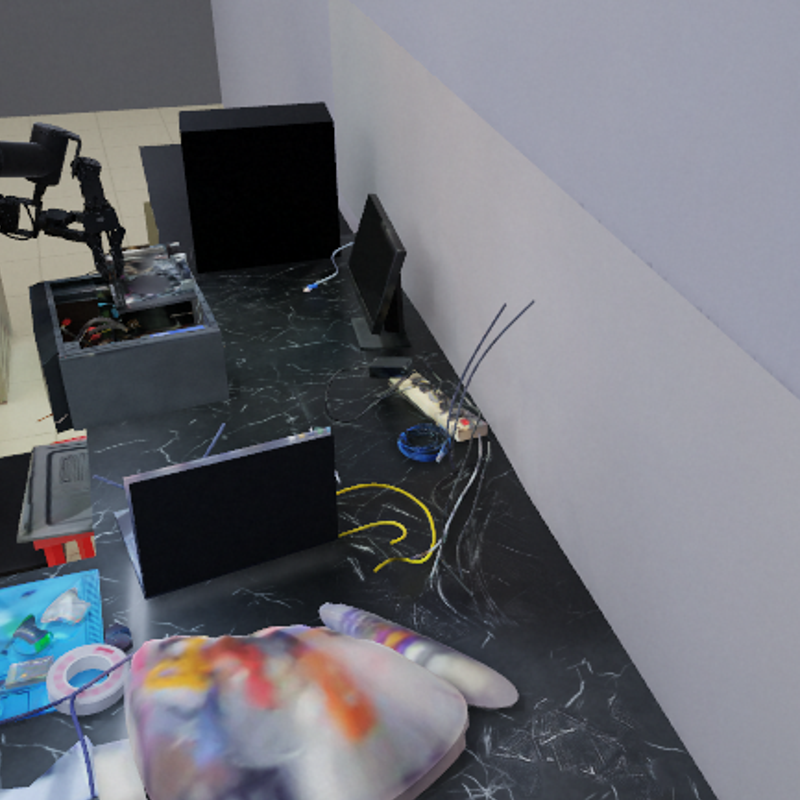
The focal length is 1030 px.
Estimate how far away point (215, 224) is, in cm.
295.9
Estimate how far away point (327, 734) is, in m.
1.507
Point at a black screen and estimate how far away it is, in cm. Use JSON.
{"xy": [211, 531], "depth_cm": 181.7}
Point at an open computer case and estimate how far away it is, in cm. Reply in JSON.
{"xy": [82, 363], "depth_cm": 221.7}
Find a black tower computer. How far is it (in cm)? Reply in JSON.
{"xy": [259, 211], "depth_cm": 299.2}
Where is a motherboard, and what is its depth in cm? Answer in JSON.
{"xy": [161, 281], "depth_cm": 243.9}
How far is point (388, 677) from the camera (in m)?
1.606
